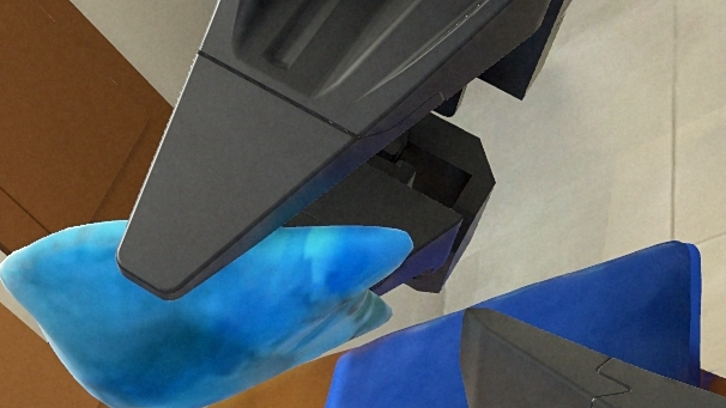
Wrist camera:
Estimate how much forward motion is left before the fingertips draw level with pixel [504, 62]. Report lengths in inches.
3 in forward.

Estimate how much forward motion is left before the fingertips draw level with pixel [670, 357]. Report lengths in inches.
5 in forward.

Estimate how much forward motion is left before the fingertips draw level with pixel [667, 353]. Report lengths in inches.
5 in forward.

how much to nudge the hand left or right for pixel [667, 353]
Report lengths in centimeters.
It's 13 cm right.

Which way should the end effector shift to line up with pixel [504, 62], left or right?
Right.

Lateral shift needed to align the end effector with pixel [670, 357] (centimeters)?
From here, 13 cm right.

